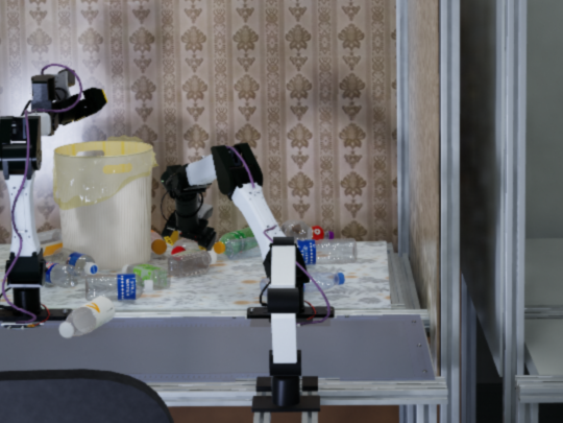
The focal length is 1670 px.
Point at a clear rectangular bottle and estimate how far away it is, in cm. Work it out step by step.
Location: (191, 260)
Endpoints: (187, 250), (192, 275)
Apparent size = sqrt((192 - 187)^2 + (275 - 250)^2) = 25 px
Real size: about 6.4 cm
Depth = focal length * real size / apparent size = 1670 * 6.4 / 25 = 427.5 cm
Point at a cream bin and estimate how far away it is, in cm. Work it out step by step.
Location: (98, 211)
Endpoints: (59, 204), (150, 201)
Apparent size = sqrt((150 - 59)^2 + (204 - 201)^2) = 91 px
Real size: about 24.0 cm
Depth = focal length * real size / apparent size = 1670 * 24.0 / 91 = 440.4 cm
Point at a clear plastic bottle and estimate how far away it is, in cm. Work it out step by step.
Location: (97, 284)
Endpoints: (85, 287), (144, 287)
Apparent size = 144 - 85 = 59 px
Real size: about 14.0 cm
Depth = focal length * real size / apparent size = 1670 * 14.0 / 59 = 396.3 cm
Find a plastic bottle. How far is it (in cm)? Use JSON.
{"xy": [316, 251], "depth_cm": 426.7}
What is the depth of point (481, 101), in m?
3.89
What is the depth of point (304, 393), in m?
3.26
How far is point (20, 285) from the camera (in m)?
3.83
